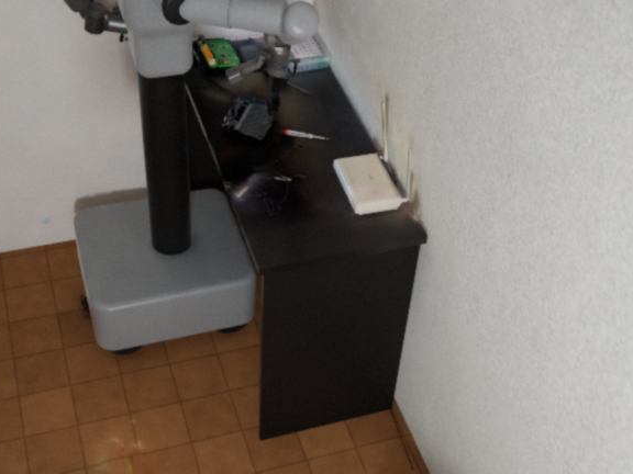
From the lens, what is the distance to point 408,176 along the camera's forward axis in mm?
2541

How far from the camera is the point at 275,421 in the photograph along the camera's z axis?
289.9 cm

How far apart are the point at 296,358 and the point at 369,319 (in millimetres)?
231

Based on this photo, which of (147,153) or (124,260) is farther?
(124,260)

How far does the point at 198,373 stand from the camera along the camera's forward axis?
311.4 cm

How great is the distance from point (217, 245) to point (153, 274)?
23.6 cm

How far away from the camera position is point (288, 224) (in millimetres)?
2544

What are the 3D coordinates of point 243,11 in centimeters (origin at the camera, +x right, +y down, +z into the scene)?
(-16.9, -52.2, 227.4)

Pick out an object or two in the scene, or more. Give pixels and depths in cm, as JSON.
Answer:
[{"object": "green circuit board", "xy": [218, 53], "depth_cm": 306.9}, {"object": "white router", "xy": [368, 194], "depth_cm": 259.0}, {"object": "black perforated router case", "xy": [254, 128], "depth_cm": 282.1}]

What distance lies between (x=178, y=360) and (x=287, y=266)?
857 mm

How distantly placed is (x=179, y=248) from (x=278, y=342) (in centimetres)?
62.7

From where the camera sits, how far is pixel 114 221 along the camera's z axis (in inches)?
127.29

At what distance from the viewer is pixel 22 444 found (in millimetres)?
2891

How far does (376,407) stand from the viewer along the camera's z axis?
301.8 cm

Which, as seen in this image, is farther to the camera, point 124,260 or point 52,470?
point 124,260

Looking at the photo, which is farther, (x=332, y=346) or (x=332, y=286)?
(x=332, y=346)

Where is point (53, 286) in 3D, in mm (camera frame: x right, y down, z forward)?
(-894, 170, 3352)

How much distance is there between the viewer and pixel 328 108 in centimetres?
292.3
